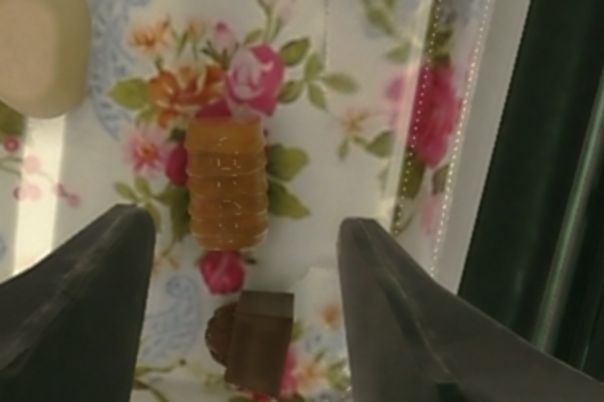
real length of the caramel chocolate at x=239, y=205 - 0.033 meters
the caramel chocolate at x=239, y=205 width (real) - 0.020 meters
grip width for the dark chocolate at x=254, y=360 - 0.022 meters
